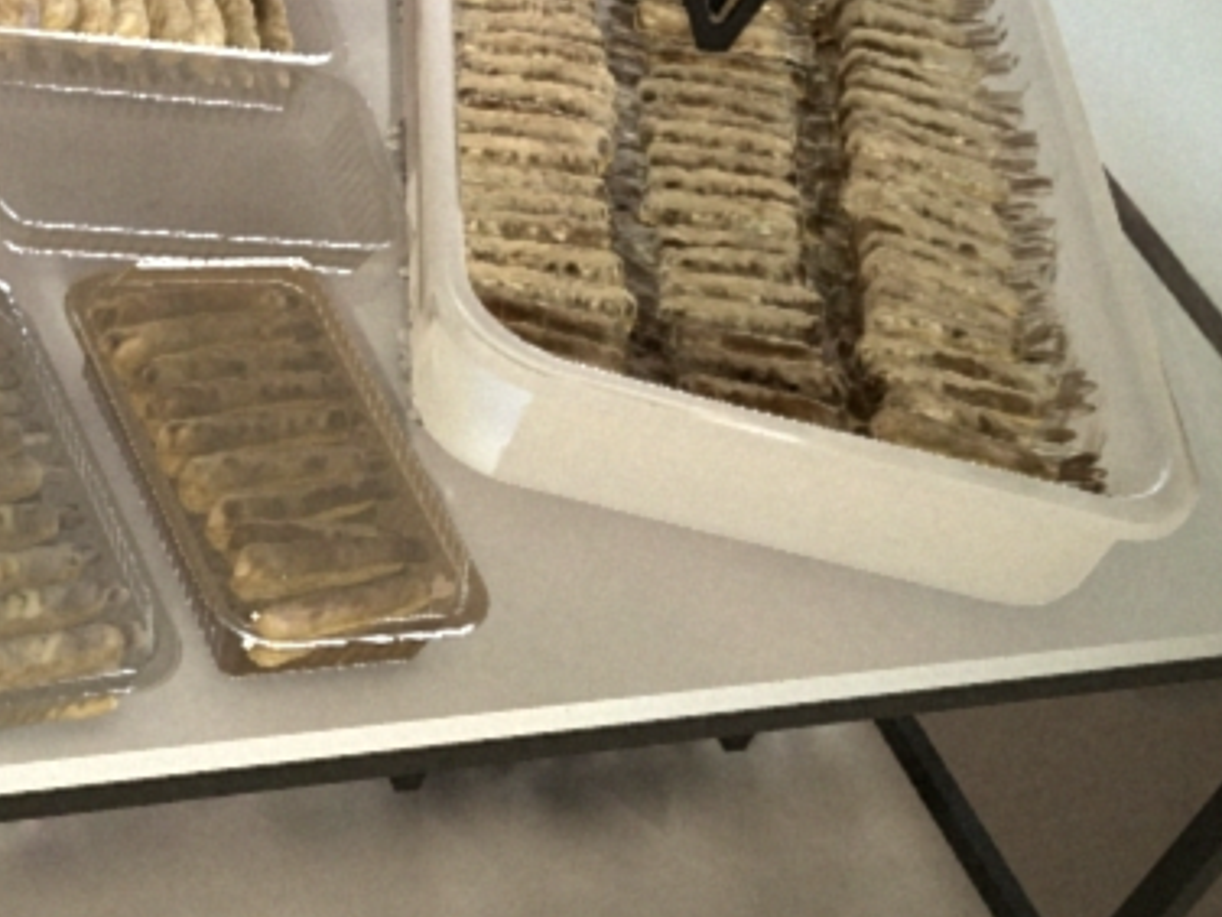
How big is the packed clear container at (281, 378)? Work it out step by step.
Real size ≈ 16.4 cm
Edges: (183, 263), (369, 666)
Apparent size = √((369 - 183)² + (666 - 263)²) = 444 px
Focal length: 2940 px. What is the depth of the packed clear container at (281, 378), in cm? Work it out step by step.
Distance from the camera = focal length · real size / apparent size = 2940 · 16.4 / 444 = 108.6 cm
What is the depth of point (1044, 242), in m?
1.29
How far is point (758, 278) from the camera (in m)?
1.26
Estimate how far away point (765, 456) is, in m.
1.12
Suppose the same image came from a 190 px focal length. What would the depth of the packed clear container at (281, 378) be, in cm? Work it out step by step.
Distance from the camera = focal length · real size / apparent size = 190 · 16.4 / 444 = 7.0 cm
